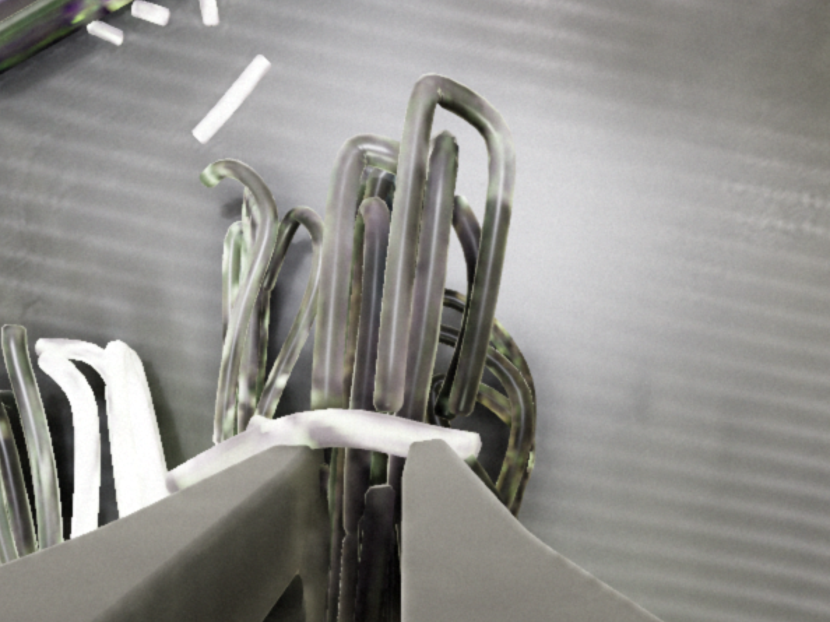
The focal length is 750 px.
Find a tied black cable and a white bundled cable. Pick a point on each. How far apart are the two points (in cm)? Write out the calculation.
Tied black cable: pixel (243, 297), depth ≈ 12.6 cm
White bundled cable: pixel (123, 394), depth ≈ 13.0 cm
Offset in the image plane ≈ 2.7 cm
Depth offset = 13.0 − 12.6 = 0.4 cm
Distance = √(offset in the image plane² + depth offset²) = √(2.7² + 0.4²) = 2.7 cm
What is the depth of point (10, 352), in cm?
12.6
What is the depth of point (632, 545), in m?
0.151
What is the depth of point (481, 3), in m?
0.148
